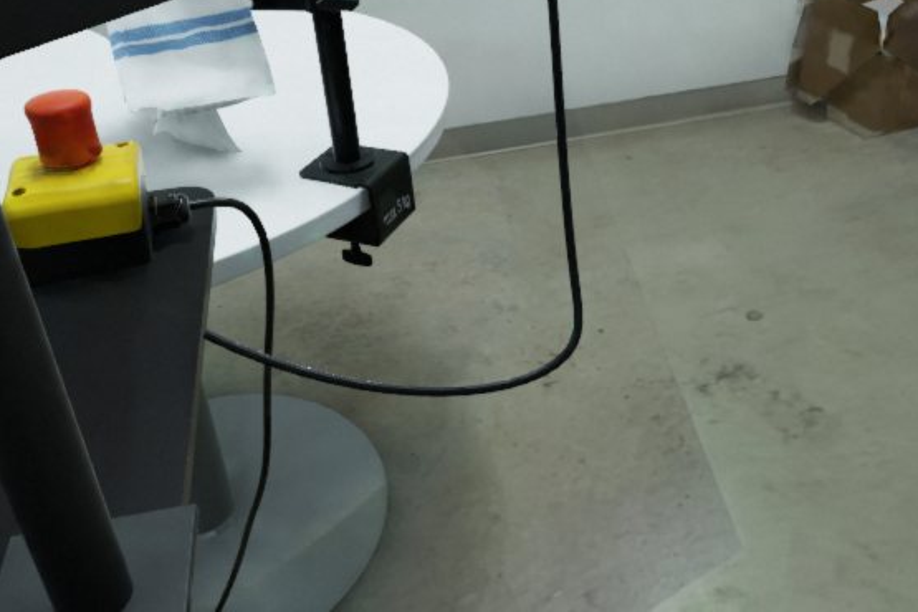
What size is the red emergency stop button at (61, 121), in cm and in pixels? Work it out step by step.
Physical size ≈ 4.6 cm
Edge pixels: (54, 90), (71, 165)
Size in the image = √((71 − 54)² + (165 − 90)²) = 77 px
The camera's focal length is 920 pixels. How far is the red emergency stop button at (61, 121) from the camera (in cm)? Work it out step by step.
Distance from the camera = focal length × physical size ÷ size in the image = 920 × 4.6 ÷ 77 = 55.0 cm
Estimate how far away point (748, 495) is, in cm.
143.0
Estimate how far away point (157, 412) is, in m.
0.446
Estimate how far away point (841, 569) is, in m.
1.300
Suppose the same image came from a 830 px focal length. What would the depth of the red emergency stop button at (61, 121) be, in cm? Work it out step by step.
Distance from the camera = focal length × physical size ÷ size in the image = 830 × 4.6 ÷ 77 = 49.6 cm
